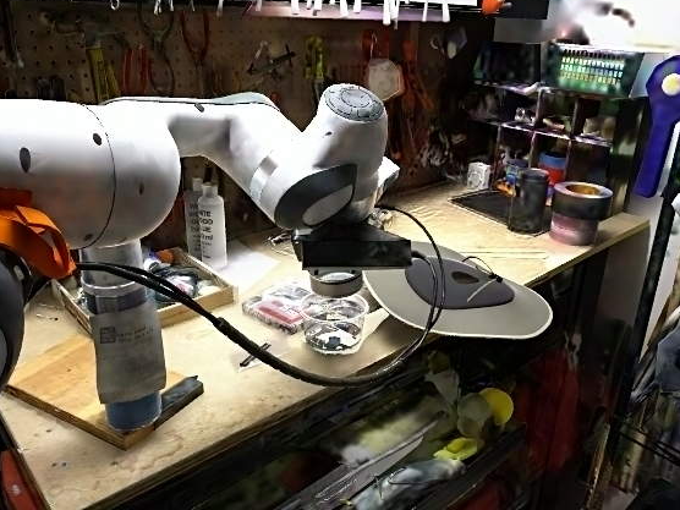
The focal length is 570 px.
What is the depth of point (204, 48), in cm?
116.5
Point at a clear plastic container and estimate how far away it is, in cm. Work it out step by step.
Position in the image: (314, 314)
Edges: (303, 322), (362, 324)
Apparent span = sqrt((362 - 303)**2 + (324 - 322)**2) = 59 px
Real span ~ 9.7 cm
Distance from the camera = focal length * real span / apparent span = 570 * 9.7 / 59 = 93.7 cm
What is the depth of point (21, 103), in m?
0.38
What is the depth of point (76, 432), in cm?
74.5
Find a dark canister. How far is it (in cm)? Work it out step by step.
Position in the image: (525, 185)
Edges: (524, 234), (533, 169)
Apparent span = sqrt((533 - 524)**2 + (234 - 169)**2) = 66 px
Real span ~ 16.7 cm
Distance from the camera = focal length * real span / apparent span = 570 * 16.7 / 66 = 144.2 cm
